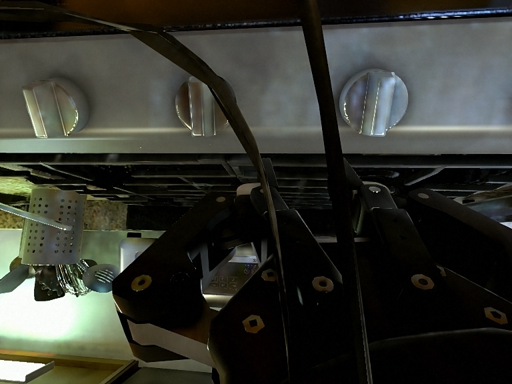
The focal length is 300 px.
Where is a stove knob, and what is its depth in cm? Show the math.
Position in the image: (360, 108)
Edge pixels: (350, 78), (396, 123)
Size in pixels = sqrt((396 - 350)**2 + (123 - 78)**2) = 64 px
Physical size ~ 4.7 cm
Distance = focal length * physical size / size in pixels = 300 * 4.7 / 64 = 22.0 cm
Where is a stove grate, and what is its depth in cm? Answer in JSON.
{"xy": [147, 159], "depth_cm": 31.9}
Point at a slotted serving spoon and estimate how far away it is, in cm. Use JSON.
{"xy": [91, 283], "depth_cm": 76.3}
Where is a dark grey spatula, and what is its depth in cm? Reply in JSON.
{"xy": [18, 278], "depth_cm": 75.2}
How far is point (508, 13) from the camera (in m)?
0.213
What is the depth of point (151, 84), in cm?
24.0
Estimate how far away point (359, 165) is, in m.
0.297
